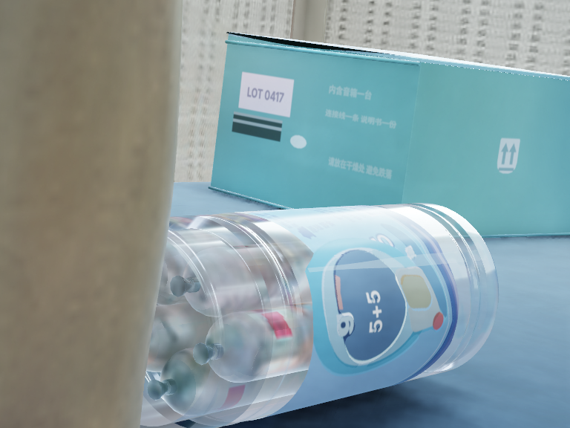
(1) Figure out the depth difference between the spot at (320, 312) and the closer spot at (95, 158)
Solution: 182 mm
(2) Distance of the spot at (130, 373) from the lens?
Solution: 136 mm
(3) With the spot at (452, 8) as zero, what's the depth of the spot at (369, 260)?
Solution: -1081 mm
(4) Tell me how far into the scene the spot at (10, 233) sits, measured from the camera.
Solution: 115 mm
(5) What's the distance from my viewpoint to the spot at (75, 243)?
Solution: 122 mm
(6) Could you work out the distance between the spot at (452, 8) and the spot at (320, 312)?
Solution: 1144 mm
